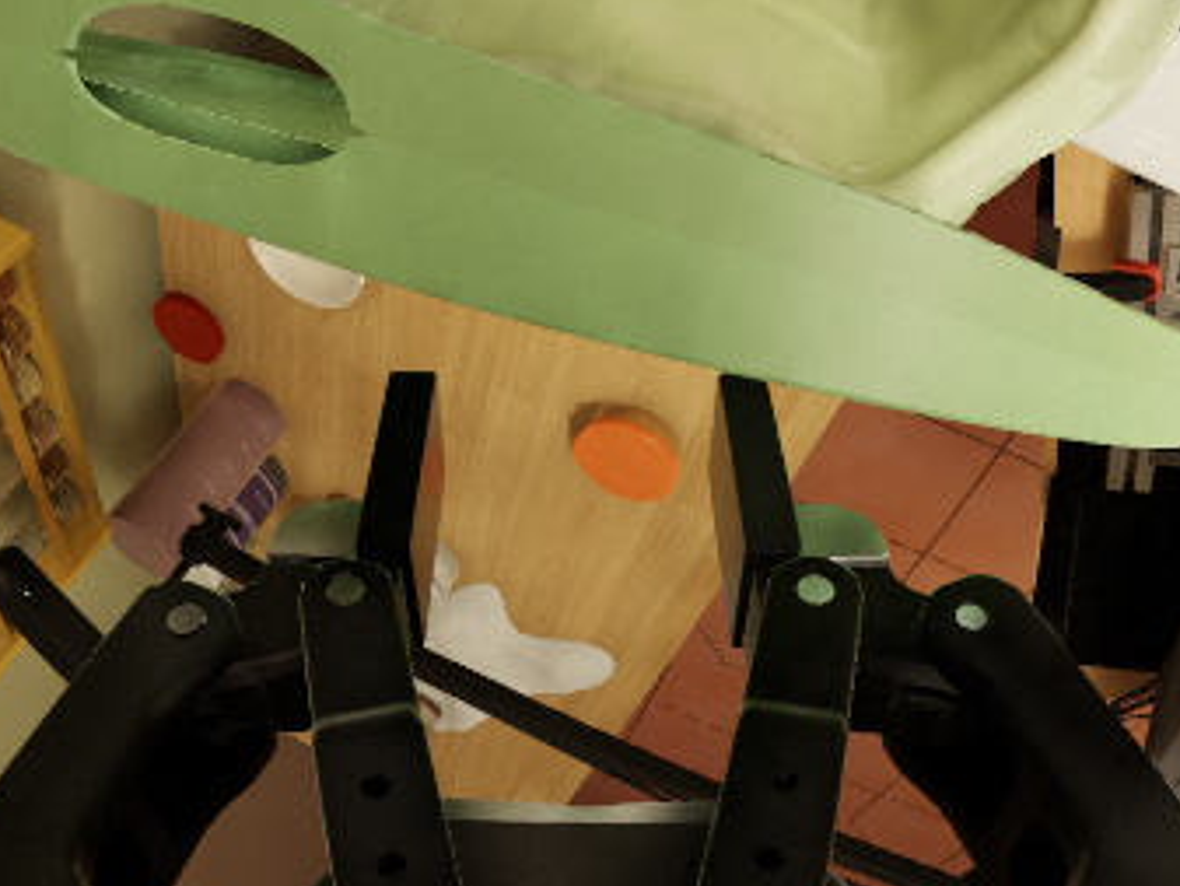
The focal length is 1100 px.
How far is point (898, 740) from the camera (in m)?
0.130
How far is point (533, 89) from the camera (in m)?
0.118
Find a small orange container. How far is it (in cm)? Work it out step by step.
Location: (642, 460)
Endpoints: (581, 427), (679, 476)
Apparent size = sqrt((679 - 581)**2 + (476 - 427)**2) = 110 px
Physical size ~ 7.5 cm
Depth = focal length * physical size / apparent size = 1100 * 7.5 / 110 = 75.0 cm
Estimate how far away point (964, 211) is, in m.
0.299
